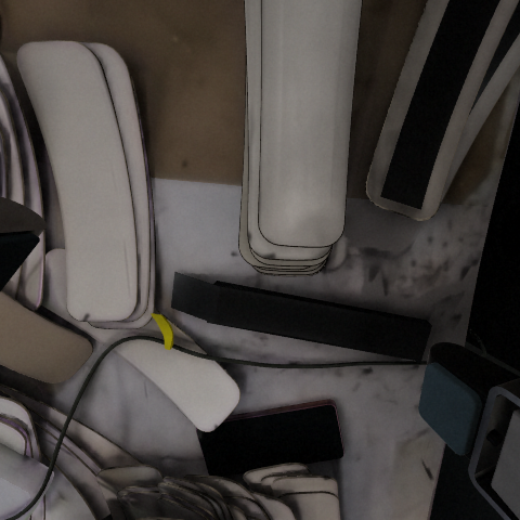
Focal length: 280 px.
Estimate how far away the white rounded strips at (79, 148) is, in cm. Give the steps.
True span: about 24.7 cm
Opposite edges: (57, 40), (114, 321)
Apparent span = sqrt((114 - 57)^2 + (321 - 40)^2) = 287 px
Depth = focal length * true span / apparent span = 280 * 24.7 / 287 = 24.1 cm
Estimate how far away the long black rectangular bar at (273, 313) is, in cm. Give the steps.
True span: about 22.5 cm
Opposite edges: (172, 292), (383, 337)
Apparent span = sqrt((383 - 172)^2 + (337 - 292)^2) = 216 px
Depth = focal length * true span / apparent span = 280 * 22.5 / 216 = 29.2 cm
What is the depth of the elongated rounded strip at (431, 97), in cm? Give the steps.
True span: about 7.3 cm
Opposite edges: (396, 83), (469, 112)
Apparent span = sqrt((469 - 396)^2 + (112 - 83)^2) = 79 px
Depth = focal length * true span / apparent span = 280 * 7.3 / 79 = 25.9 cm
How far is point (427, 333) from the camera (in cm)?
29.3
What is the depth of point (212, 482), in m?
0.309
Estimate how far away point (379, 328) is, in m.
0.291
